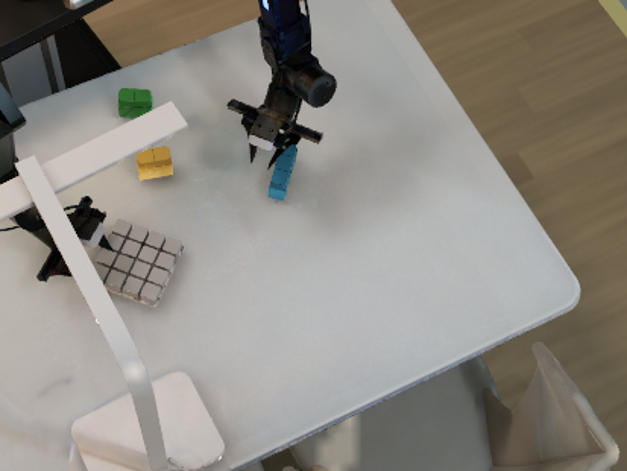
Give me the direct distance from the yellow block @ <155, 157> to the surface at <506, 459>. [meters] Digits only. 0.9
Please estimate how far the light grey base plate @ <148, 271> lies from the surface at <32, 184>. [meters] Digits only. 0.5
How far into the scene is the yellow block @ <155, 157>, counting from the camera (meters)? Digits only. 1.9
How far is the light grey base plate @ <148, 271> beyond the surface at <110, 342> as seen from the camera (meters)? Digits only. 0.5
